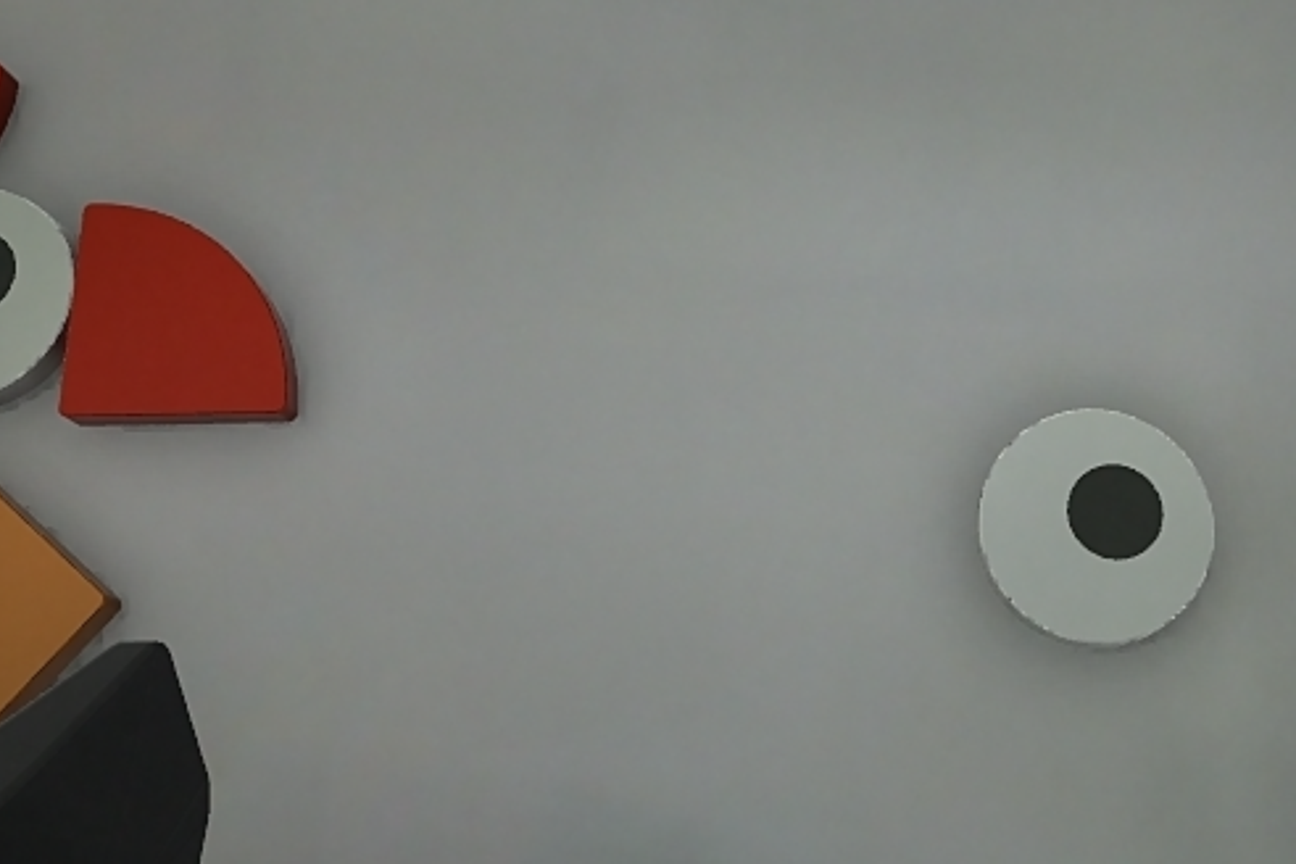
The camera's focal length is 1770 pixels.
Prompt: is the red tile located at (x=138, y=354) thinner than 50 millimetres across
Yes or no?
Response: Yes.

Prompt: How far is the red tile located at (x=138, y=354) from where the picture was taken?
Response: Seen from the camera, the red tile located at (x=138, y=354) lies at a depth of 7.6 inches.

